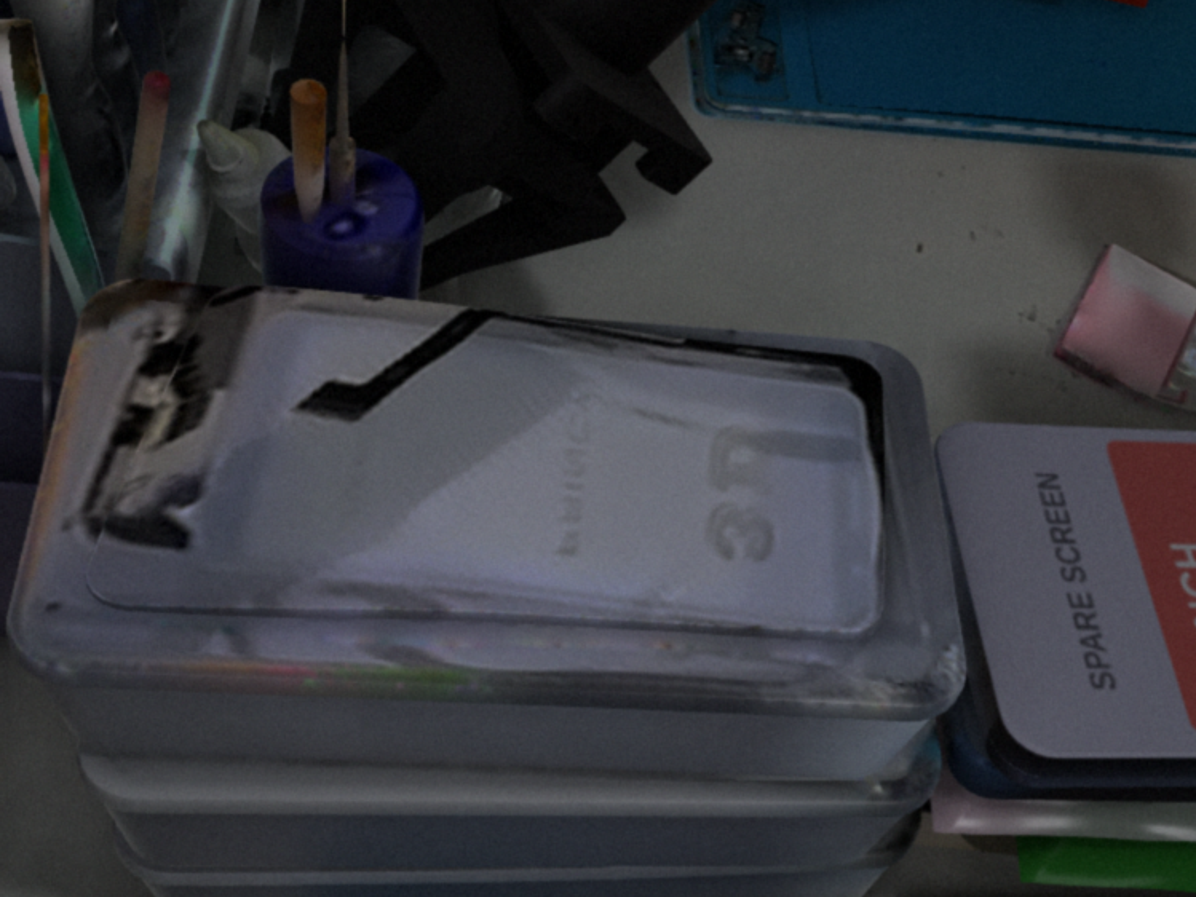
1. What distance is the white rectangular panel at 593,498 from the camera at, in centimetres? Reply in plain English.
I'd say 39.8 cm.
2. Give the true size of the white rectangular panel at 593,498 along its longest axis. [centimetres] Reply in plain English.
Probably 15.5 cm.
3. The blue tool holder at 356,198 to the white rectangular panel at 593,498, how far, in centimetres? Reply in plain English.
It comes to 9.3 cm.
